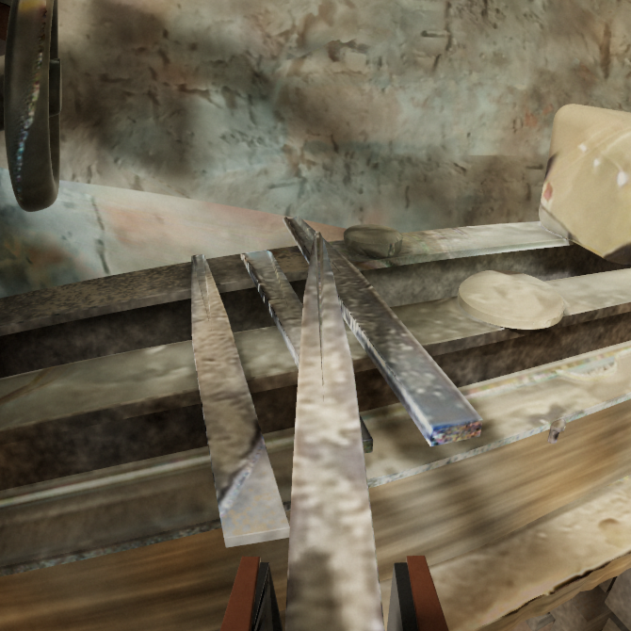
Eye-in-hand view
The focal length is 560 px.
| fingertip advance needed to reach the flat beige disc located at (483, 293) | 28.6 centimeters |
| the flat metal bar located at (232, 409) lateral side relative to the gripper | left |
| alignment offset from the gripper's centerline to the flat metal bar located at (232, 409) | left: 4.9 centimeters and down: 2.8 centimeters |
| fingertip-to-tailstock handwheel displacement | left: 13.9 centimeters, up: 12.7 centimeters and forward: 16.2 centimeters |
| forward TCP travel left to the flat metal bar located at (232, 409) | 15.0 centimeters |
